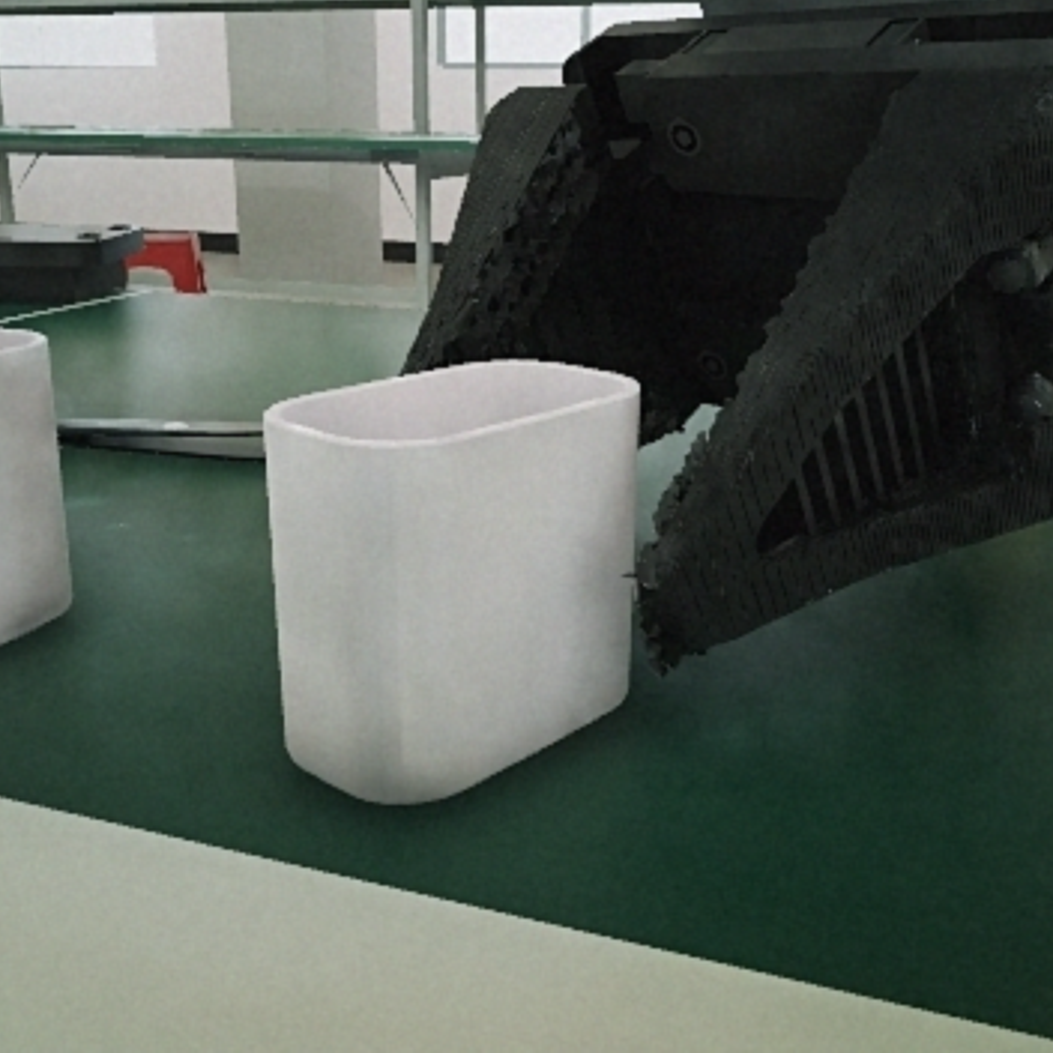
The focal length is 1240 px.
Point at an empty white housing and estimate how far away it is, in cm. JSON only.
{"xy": [417, 510], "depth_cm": 13.1}
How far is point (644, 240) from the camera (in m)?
0.220
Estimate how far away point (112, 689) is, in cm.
17.0
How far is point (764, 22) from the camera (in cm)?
20.3
